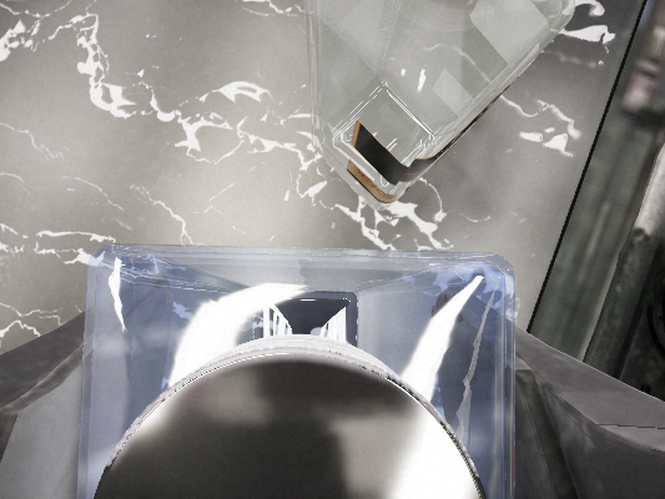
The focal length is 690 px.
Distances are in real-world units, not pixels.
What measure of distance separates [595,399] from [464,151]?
324 millimetres

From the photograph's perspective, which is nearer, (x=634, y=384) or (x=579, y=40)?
(x=634, y=384)

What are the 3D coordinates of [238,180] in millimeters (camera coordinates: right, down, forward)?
(-53, -39, 394)

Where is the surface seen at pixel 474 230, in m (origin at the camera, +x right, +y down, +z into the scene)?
(0.081, -0.011, 0.396)

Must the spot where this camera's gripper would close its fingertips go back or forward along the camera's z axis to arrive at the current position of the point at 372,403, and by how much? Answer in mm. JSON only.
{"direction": "back", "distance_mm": 80}

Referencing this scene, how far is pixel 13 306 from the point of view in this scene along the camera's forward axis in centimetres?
38.4

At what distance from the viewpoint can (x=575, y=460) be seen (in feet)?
0.273

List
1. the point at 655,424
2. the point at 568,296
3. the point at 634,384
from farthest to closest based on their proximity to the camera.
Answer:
the point at 568,296, the point at 634,384, the point at 655,424

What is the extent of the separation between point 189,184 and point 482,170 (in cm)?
16.7

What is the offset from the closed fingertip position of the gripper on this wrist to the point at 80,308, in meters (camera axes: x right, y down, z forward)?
(-0.136, 0.028, 0.246)

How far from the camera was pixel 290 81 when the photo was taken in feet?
1.311

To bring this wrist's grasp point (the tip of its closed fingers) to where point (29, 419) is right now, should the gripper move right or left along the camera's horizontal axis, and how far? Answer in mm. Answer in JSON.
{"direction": "left", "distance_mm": 28}

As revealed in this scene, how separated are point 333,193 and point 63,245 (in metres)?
0.156

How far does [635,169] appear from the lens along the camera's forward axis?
1.339 ft

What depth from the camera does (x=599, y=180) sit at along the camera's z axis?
40.7cm

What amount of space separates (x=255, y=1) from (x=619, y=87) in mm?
219

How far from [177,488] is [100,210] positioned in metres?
0.355

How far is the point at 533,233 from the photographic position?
1.301 ft

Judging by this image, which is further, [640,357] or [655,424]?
[640,357]

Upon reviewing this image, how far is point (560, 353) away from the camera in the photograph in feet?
0.340

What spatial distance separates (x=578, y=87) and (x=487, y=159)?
0.222 ft

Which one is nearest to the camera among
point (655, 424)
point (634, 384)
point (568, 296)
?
point (655, 424)

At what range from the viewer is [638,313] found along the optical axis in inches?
14.95

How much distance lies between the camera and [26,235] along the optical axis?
0.388 meters

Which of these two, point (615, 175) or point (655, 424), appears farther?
point (615, 175)

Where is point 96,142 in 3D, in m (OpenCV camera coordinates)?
(-0.135, -0.061, 0.393)

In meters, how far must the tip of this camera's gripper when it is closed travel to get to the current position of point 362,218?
0.257
